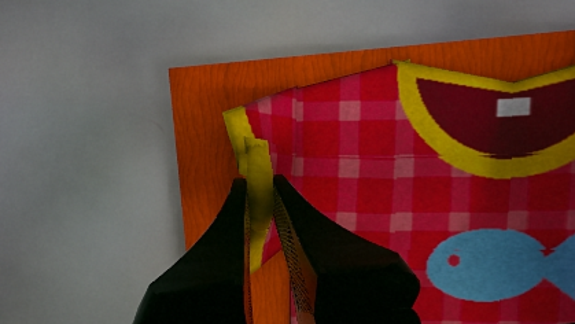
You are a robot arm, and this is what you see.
What's the camera's distance to point (284, 19)? In cm, please.
25.8
Tell me whether point (540, 25) is closer to the camera than point (411, 177).
Nope.
Estimate the distance from the camera to point (482, 279). In cm, please.
18.9
